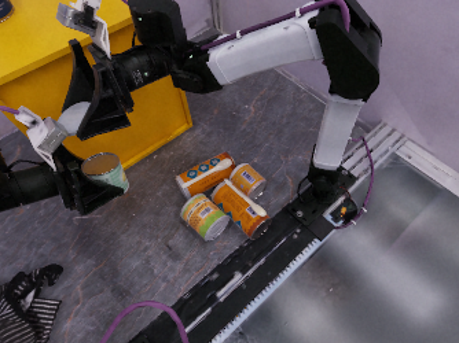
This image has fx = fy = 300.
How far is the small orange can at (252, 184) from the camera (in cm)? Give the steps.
Physical span: about 8.6 cm
Edge pixels: (237, 171), (262, 193)
Span in pixels = sqrt((262 - 237)^2 + (193 - 171)^2) = 33 px
Distance from the camera = focal length * physical span / span in pixels = 300 * 8.6 / 33 = 78.2 cm
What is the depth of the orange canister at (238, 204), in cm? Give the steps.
Physical span: about 14.7 cm
Edge pixels: (221, 188), (265, 231)
Span in pixels = sqrt((265 - 221)^2 + (231 - 188)^2) = 62 px
Distance from the camera = focal length * physical span / span in pixels = 300 * 14.7 / 62 = 71.1 cm
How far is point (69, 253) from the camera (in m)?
0.70
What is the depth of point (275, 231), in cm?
72.3
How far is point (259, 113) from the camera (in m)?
0.92
